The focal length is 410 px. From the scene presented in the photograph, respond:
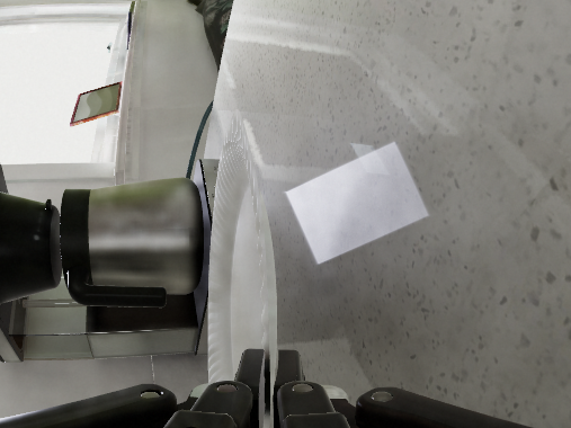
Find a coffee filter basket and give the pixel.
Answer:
(18, 260)

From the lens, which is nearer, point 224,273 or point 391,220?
point 391,220

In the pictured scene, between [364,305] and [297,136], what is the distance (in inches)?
5.82

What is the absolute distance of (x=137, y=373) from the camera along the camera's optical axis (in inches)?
22.51

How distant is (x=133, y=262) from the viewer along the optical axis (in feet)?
1.47

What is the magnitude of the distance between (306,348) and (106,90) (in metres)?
1.11

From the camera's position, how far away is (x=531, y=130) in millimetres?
123

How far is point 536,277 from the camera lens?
121 millimetres

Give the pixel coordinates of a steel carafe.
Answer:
[137, 252]

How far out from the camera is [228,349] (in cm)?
29.4

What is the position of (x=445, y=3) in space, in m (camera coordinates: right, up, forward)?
(0.071, 0.094, 0.159)

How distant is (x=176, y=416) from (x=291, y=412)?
2.4 centimetres

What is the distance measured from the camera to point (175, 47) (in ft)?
4.92

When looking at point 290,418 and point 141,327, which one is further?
point 141,327

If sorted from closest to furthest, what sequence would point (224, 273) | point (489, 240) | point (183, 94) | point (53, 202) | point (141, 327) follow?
point (489, 240), point (224, 273), point (141, 327), point (53, 202), point (183, 94)

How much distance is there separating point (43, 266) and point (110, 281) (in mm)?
84

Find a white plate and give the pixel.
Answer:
[230, 329]

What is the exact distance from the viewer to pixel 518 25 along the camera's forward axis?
0.12m

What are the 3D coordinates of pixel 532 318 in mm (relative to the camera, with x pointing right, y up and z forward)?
(85, -34, 121)

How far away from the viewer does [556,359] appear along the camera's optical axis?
0.11 metres
